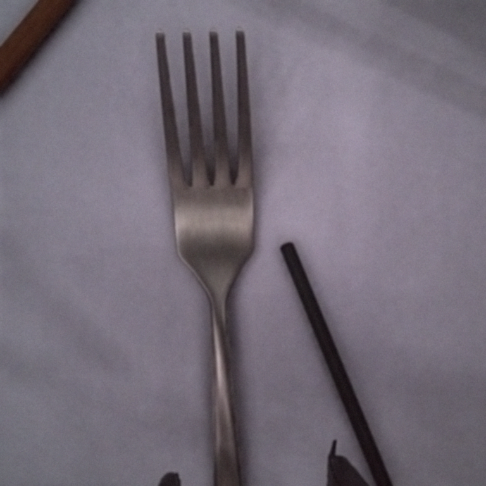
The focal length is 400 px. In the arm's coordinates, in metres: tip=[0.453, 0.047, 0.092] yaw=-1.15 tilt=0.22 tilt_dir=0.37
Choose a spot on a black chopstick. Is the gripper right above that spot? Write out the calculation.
Black chopstick: at (330, 355)
Where the gripper would land: (246, 404)
Error right in the picture ≈ 0.025 m
Error up in the picture ≈ 0.017 m
Picture right, in the arm's axes = (cos(yaw), sin(yaw)) = (cos(-1.15), sin(-1.15)) = (0.408, -0.913)
Picture up, in the arm's axes = (-sin(yaw), cos(yaw)) = (0.913, 0.408)
Move = error right * picture right + error up * picture up = 0.025 * (0.408, -0.913) + 0.017 * (0.913, 0.408) = (0.026, -0.016) m
Target = tip + move = (0.453, 0.047) + (0.026, -0.016) = (0.479, 0.031) m
Length of the move = sqrt(0.026^2 + (-0.016)^2) = 0.031 m
Lined up (within 0.02 m)? 0.031 >= 0.02, so no
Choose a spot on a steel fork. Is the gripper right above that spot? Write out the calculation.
Steel fork: at (203, 245)
Where the gripper would land: (246, 404)
Error right in the picture ≈ -0.012 m
Error up in the picture ≈ 0.052 m
Picture right, in the arm's axes = (cos(yaw), sin(yaw)) = (cos(-1.15), sin(-1.15)) = (0.408, -0.913)
Picture up, in the arm's axes = (-sin(yaw), cos(yaw)) = (0.913, 0.408)
Move = error right * picture right + error up * picture up = -0.012 * (0.408, -0.913) + 0.052 * (0.913, 0.408) = (0.043, 0.032) m
Target = tip + move = (0.453, 0.047) + (0.043, 0.032) = (0.496, 0.079) m
Length of the move = sqrt(0.043^2 + 0.032^2) = 0.054 m
Lined up (within 0.02 m)? 0.054 >= 0.02, so no
